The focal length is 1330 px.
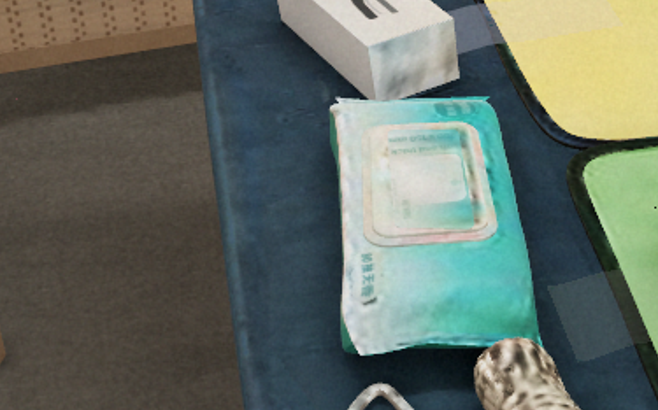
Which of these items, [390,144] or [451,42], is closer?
[390,144]

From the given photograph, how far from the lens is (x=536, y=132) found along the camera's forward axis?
800 mm

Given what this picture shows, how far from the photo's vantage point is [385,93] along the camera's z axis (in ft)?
2.70

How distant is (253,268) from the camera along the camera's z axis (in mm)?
709

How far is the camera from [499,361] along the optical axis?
59.7cm

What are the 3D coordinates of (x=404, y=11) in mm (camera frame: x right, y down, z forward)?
(47, -121, 827)

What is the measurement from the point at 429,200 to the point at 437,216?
0.044 feet

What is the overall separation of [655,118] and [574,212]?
106 millimetres

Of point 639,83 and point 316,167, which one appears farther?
point 639,83

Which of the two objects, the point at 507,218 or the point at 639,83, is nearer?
the point at 507,218

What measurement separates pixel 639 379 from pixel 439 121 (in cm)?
18.8

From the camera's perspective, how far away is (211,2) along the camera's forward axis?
3.069ft

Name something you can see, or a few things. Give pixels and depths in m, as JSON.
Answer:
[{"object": "teal wet wipes pack", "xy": [467, 239], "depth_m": 0.657}]

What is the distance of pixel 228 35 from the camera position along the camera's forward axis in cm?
89.9

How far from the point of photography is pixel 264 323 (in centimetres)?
67.5

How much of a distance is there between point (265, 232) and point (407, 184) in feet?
0.30

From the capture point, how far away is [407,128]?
72.8 cm

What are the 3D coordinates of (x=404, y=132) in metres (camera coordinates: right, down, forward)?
(0.041, -0.040, 0.725)
